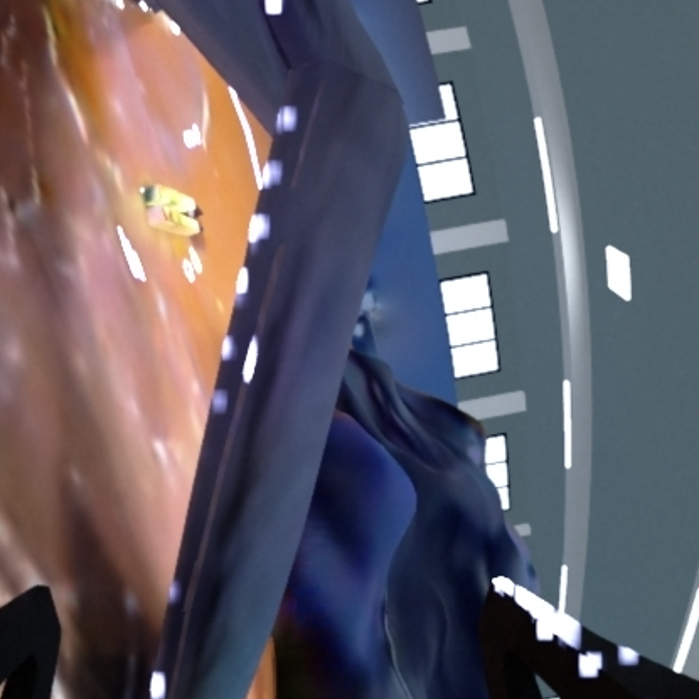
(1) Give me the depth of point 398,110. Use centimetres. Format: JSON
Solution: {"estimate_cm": 13.9}
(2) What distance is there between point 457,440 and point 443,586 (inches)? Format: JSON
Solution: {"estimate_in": 8.9}
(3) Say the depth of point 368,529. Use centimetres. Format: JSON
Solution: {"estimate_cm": 43.4}
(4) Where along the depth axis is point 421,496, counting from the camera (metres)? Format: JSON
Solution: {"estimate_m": 0.577}
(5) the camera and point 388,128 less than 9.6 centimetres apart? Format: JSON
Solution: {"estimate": false}
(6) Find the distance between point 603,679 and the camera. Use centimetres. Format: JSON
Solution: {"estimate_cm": 6.7}
